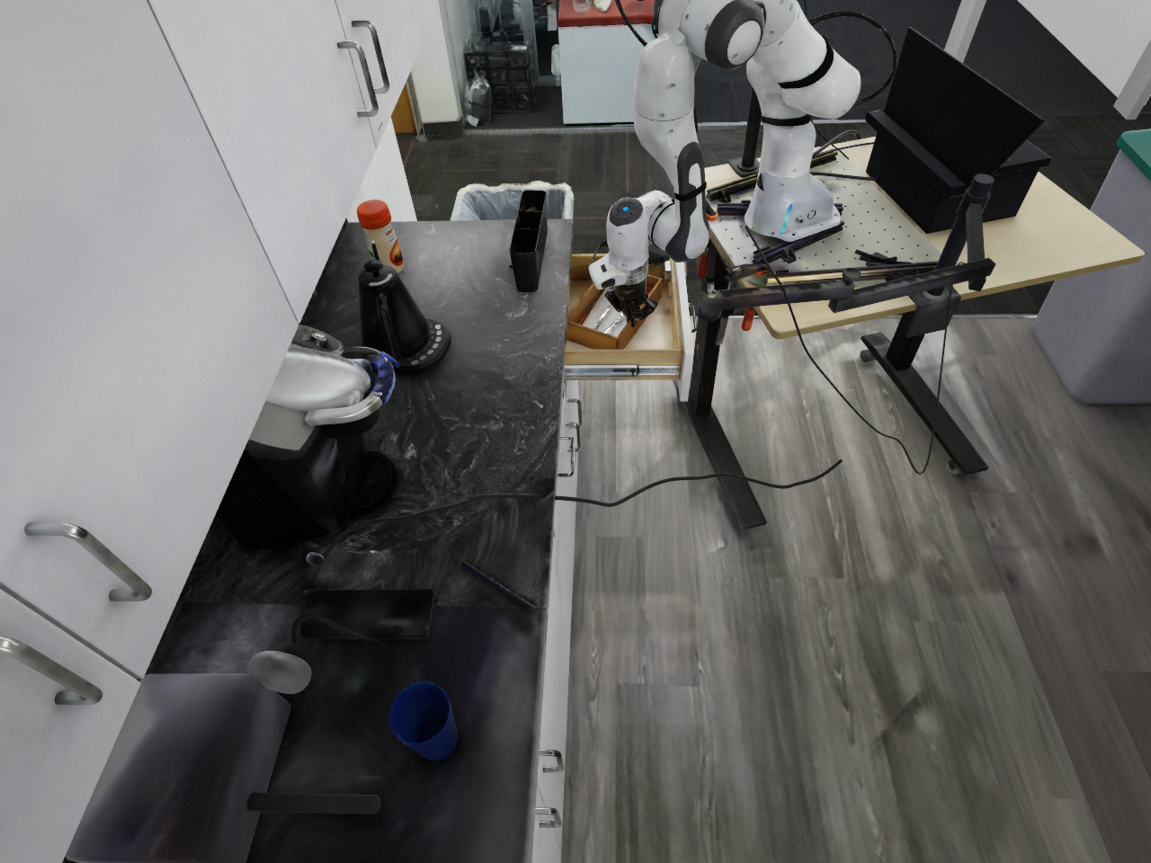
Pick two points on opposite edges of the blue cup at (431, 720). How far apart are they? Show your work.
True size ~ 7.9 cm
Edges: (392, 731), (453, 714)
Apparent size = sqrt((453 - 392)**2 + (731 - 714)**2) = 63 px
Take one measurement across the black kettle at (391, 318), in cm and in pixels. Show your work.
True size ~ 12.7 cm
Edges: (360, 327), (420, 311)
Apparent size = sqrt((420 - 360)**2 + (327 - 311)**2) = 62 px
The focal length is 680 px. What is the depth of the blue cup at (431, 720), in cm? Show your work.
Depth = focal length * true size / apparent size = 680 * 7.9 / 63 = 85.3 cm
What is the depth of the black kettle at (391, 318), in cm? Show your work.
Depth = focal length * true size / apparent size = 680 * 12.7 / 62 = 139.3 cm
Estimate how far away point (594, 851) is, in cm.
162.1
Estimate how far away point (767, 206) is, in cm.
157.1
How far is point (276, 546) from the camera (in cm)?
117.6
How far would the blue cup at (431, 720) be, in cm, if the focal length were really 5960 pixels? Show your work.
Depth = focal length * true size / apparent size = 5960 * 7.9 / 63 = 747.4 cm
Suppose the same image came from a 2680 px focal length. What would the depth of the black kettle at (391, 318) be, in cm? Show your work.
Depth = focal length * true size / apparent size = 2680 * 12.7 / 62 = 549.0 cm
